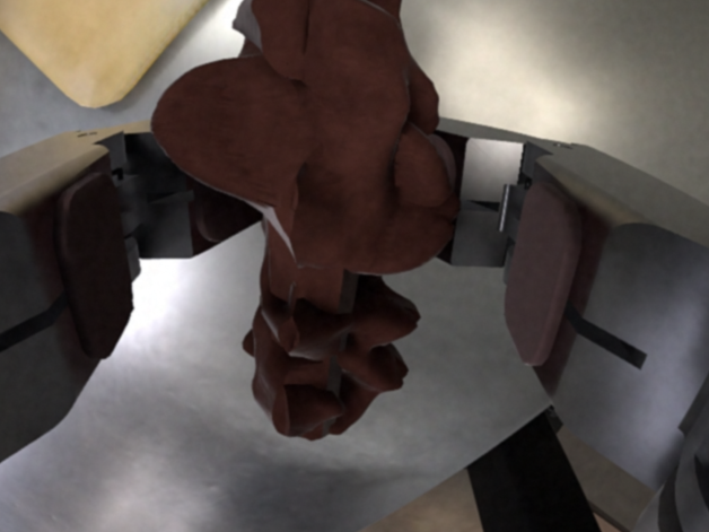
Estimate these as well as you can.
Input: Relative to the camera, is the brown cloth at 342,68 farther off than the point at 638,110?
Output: no
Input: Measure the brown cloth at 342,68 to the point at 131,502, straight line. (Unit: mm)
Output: ~430 mm
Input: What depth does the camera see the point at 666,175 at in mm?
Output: ~228 mm
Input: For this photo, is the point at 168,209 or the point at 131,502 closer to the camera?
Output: the point at 168,209
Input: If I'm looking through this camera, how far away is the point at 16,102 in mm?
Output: ~199 mm
